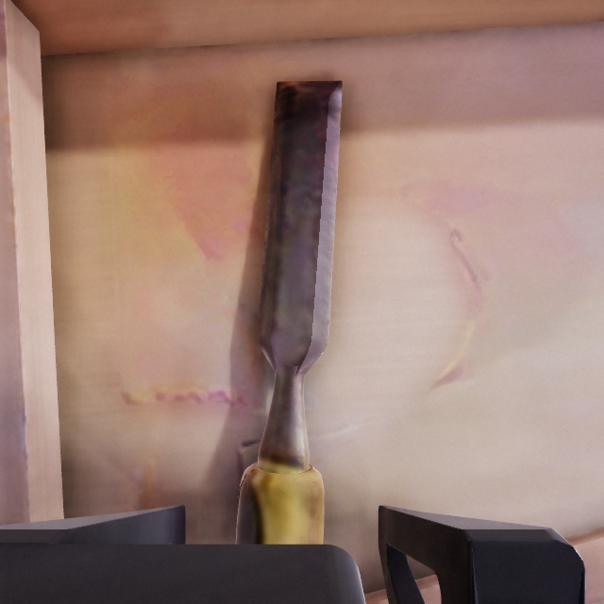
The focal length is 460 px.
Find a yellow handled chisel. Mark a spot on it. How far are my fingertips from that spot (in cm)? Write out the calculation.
Where the fingertips would meet: at (281, 526), depth ~ 15.2 cm
Yellow handled chisel: at (296, 171), depth ~ 15.2 cm
Ahead = object depth - fingertip depth = 15.2 - 15.2 = 0.0 cm
Right of the fingertips ~ 0.5 cm
Down from the fingertips ~ -11.8 cm
Total distance = sqrt(ahead**2 + right**2 + down**2) = sqrt(0.0**2 + 0.5**2 + (-11.8)**2) = 11.8 cm
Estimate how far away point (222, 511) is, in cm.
15.7
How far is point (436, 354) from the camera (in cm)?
15.9
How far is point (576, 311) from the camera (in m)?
0.160
